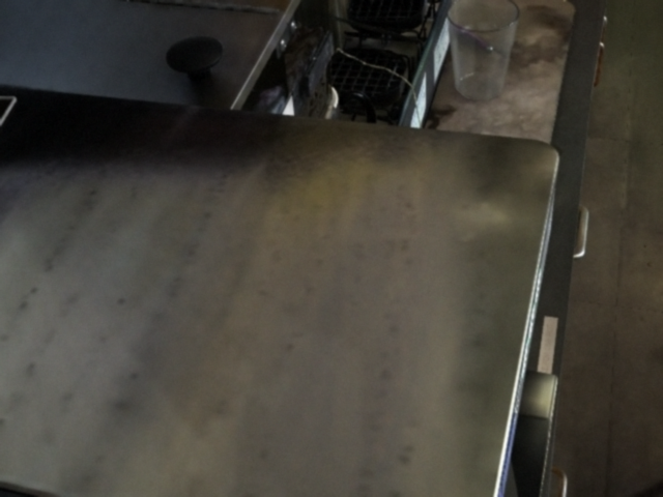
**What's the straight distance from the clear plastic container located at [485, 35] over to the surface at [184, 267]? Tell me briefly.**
Somewhere around 85.0 cm.

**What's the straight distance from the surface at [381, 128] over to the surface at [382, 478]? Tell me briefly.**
Somewhere around 18.9 cm.

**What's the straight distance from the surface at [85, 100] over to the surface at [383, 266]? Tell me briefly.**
Somewhere around 20.2 cm.

